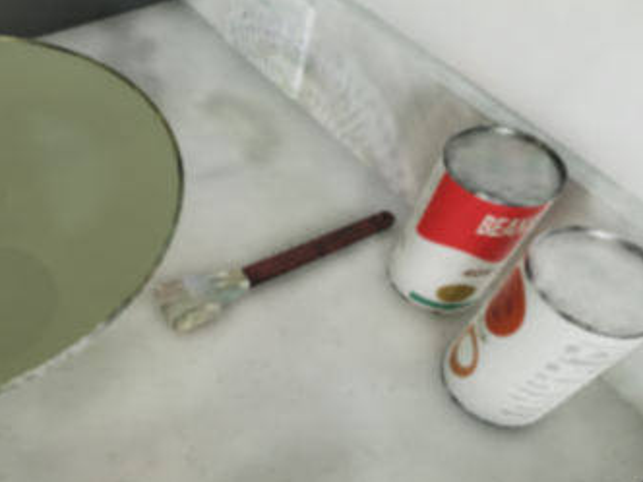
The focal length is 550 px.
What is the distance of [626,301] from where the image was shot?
1.081 ft

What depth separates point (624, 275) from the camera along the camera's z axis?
342 millimetres

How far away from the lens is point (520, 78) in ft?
1.439

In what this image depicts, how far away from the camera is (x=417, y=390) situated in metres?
0.392

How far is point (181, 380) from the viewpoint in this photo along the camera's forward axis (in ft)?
1.158

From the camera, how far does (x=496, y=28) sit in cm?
44.1

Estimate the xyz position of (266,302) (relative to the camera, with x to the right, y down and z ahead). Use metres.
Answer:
(-0.048, 0.051, 0.415)

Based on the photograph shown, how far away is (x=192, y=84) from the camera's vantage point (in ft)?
1.930

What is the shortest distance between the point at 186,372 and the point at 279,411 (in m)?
0.069

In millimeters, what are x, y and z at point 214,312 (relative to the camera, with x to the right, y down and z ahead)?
(-83, 55, 390)

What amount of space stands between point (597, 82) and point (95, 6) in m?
0.500

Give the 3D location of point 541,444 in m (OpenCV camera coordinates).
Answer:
(0.135, 0.139, 0.384)

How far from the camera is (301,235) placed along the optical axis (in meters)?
0.471

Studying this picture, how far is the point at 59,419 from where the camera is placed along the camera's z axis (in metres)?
0.311
